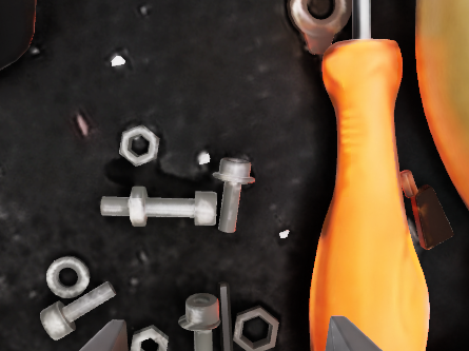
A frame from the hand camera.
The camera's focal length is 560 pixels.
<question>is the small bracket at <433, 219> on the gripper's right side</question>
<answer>Yes.</answer>
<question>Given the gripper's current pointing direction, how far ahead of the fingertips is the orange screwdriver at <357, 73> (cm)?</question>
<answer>It's 6.1 cm.</answer>
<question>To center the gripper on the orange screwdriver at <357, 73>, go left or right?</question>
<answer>Right!</answer>
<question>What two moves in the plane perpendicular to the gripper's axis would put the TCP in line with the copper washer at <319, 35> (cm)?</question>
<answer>Shift 2.7 cm to the right and 4.4 cm up.</answer>
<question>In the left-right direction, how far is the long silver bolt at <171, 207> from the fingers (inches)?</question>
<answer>From here, 0.6 in to the left.</answer>
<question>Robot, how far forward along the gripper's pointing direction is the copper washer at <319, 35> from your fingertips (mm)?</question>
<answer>Roughly 78 mm.</answer>
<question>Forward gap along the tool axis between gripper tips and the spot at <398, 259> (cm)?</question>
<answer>Looks like 3.7 cm.</answer>
